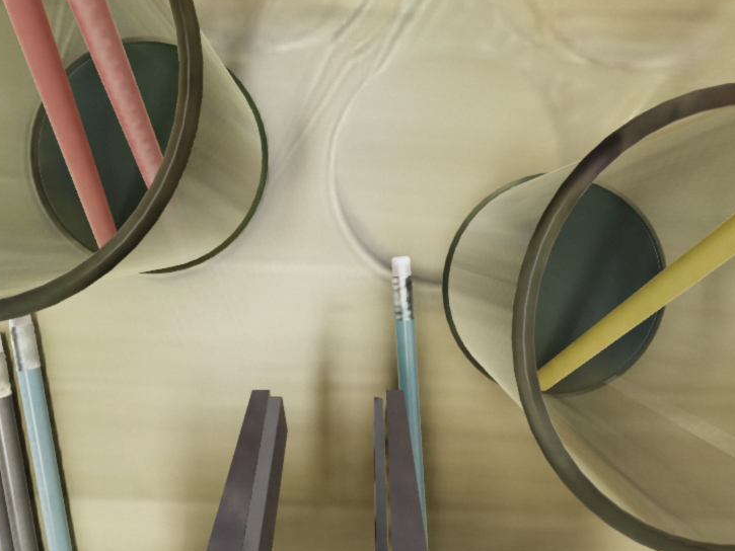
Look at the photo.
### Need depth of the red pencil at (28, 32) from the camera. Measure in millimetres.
110 millimetres

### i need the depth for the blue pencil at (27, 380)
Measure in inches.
7.2 inches

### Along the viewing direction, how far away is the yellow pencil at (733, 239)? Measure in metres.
0.113 metres

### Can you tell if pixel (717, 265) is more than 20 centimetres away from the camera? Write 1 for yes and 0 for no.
0

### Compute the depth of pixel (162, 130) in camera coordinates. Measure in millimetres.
184 millimetres

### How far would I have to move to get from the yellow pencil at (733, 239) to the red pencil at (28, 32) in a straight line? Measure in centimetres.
15.9 centimetres

